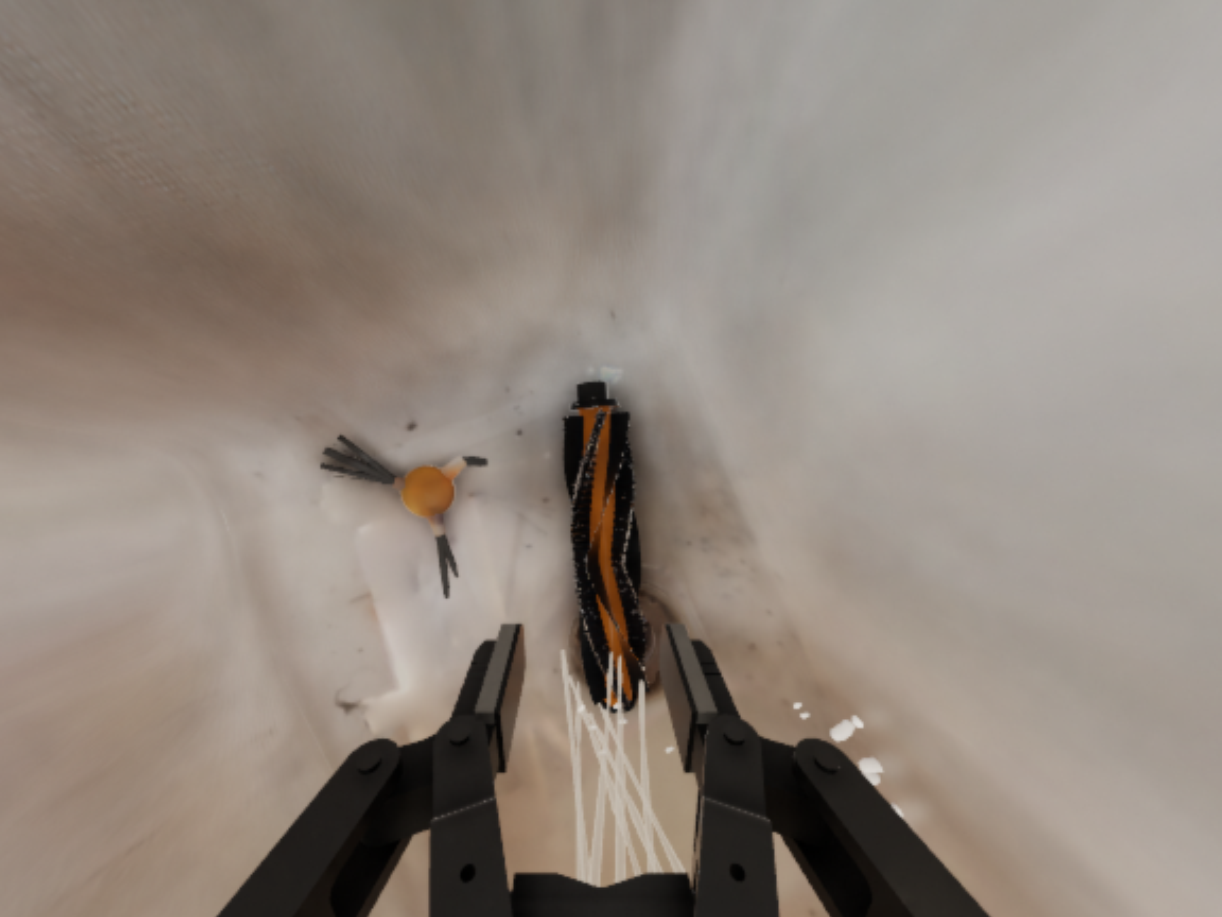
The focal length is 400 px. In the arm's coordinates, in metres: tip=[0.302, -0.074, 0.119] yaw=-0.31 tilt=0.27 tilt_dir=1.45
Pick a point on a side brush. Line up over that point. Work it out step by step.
Side brush: at (433, 497)
Spot straight below the gripper: (596, 587)
Gap right in the picture: about -0.089 m
Gap up in the picture: about 0.044 m
Picture right, in the arm's axes = (cos(yaw), sin(yaw)) = (cos(-0.31), sin(-0.31)) = (0.952, -0.305)
Picture up, in the arm's axes = (-sin(yaw), cos(yaw)) = (0.305, 0.952)
Move = gap right * picture right + gap up * picture up = -0.089 * (0.952, -0.305) + 0.044 * (0.305, 0.952) = (-0.071, 0.069) m
Goal = tip + move = (0.302, -0.074) + (-0.071, 0.069) = (0.231, -0.005) m
Length of the move = sqrt((-0.071)^2 + 0.069^2) = 0.099 m
Already lined up (within 0.02 m)? 0.099 >= 0.02, so no
